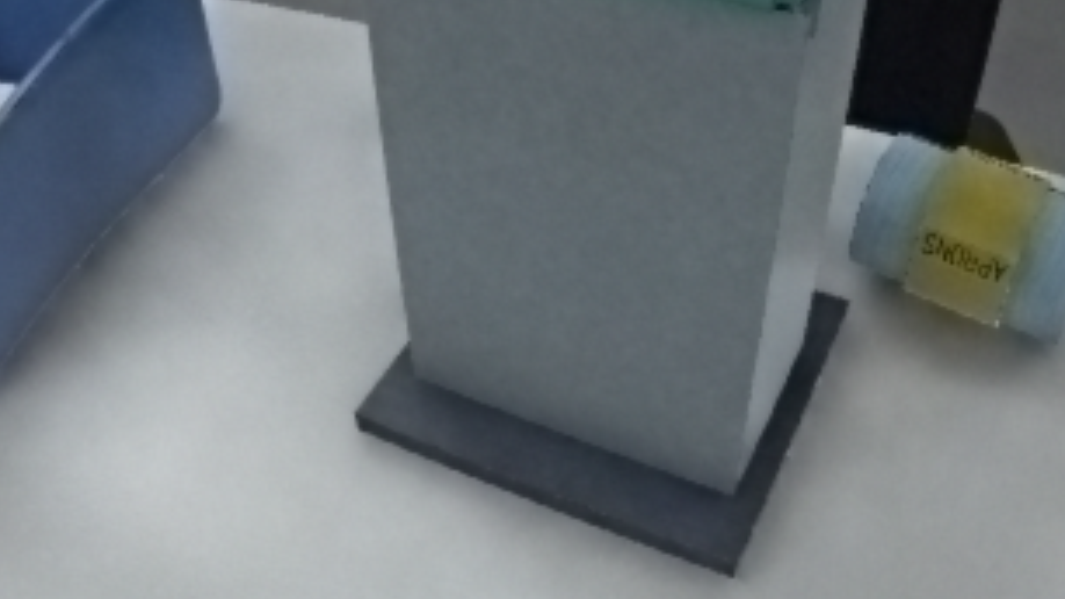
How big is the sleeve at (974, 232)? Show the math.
True size ~ 7.3 cm
Edges: (947, 306), (1002, 160)
Apparent size = sqrt((1002 - 947)**2 + (306 - 160)**2) = 156 px
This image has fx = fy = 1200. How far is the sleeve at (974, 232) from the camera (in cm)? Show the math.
Depth = focal length * true size / apparent size = 1200 * 7.3 / 156 = 56.2 cm
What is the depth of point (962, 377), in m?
0.544
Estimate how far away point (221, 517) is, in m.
0.479
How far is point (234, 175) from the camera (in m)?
0.642
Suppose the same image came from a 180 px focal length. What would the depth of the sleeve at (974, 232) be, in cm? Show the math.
Depth = focal length * true size / apparent size = 180 * 7.3 / 156 = 8.4 cm
